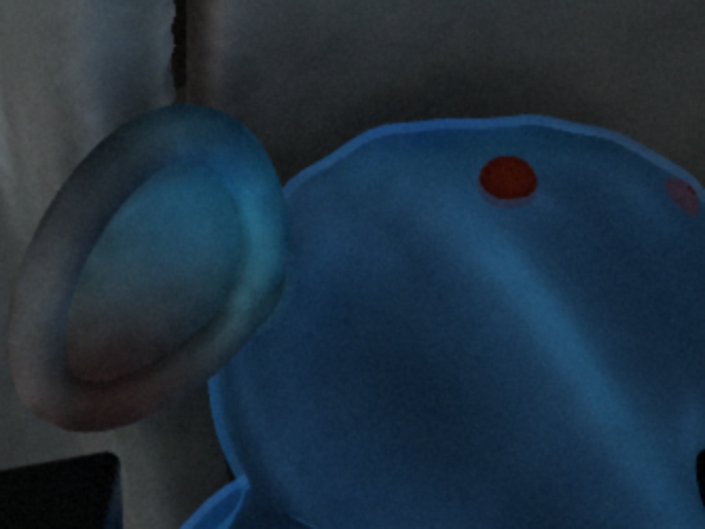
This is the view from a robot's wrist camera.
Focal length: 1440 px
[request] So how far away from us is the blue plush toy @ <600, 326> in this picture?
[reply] 0.087 m
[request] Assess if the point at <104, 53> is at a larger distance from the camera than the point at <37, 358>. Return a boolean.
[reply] True
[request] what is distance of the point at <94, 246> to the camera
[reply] 0.080 m
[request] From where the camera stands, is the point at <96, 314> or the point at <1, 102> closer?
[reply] The point at <96, 314>
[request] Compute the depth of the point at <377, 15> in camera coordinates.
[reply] 0.114 m
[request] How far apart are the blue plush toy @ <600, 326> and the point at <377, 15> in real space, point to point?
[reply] 0.038 m
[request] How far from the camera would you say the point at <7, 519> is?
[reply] 0.079 m
